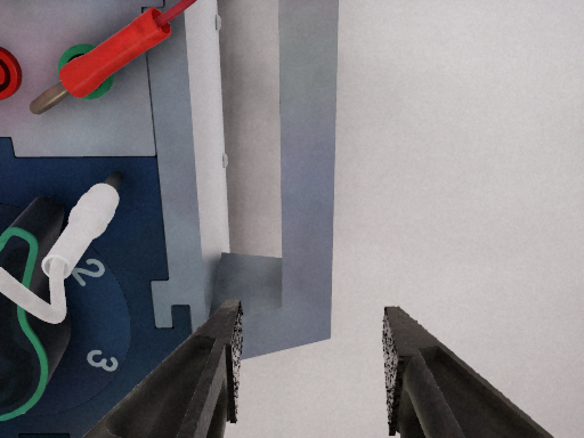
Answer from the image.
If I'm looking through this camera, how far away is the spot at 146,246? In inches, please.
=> 7.1 inches.
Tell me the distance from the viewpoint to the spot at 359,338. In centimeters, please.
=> 29.0 centimeters.
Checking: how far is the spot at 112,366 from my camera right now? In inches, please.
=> 7.8 inches.
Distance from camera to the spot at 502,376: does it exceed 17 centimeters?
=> Yes.
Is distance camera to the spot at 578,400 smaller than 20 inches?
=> Yes.
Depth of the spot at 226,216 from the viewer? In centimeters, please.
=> 25.2 centimeters.
